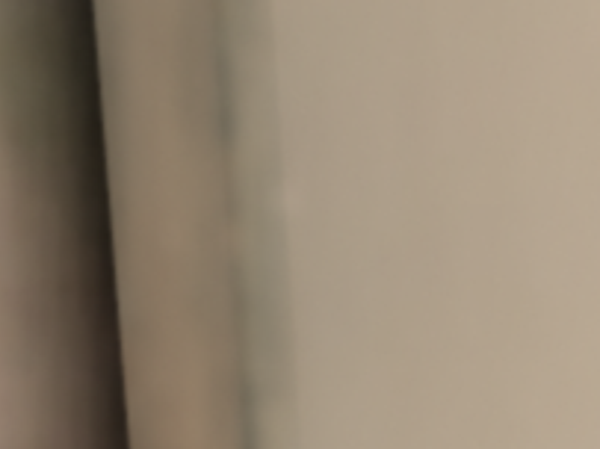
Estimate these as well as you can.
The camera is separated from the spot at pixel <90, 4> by 10.3 cm.
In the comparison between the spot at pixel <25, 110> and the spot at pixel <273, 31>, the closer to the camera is the spot at pixel <273, 31>.
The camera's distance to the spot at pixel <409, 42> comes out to 8.5 cm.
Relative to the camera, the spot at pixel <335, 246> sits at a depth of 8.4 cm.
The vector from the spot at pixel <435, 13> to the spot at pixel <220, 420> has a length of 2.1 cm.
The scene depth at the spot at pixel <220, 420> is 8.8 cm.
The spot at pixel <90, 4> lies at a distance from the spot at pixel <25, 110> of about 0.7 cm.
